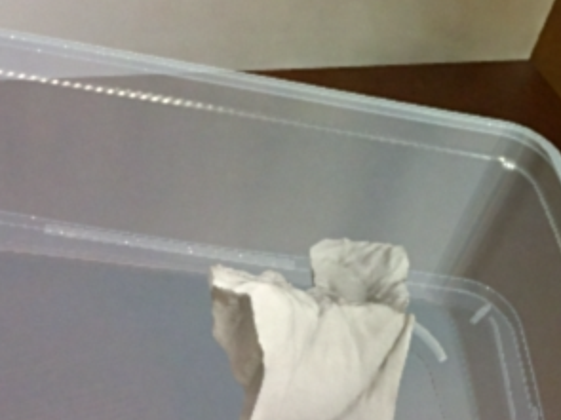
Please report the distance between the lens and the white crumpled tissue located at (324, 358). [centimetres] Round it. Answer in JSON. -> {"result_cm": 28}
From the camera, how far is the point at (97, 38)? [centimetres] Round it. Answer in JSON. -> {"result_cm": 45}
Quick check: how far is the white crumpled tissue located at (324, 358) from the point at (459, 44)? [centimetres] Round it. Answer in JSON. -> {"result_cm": 33}
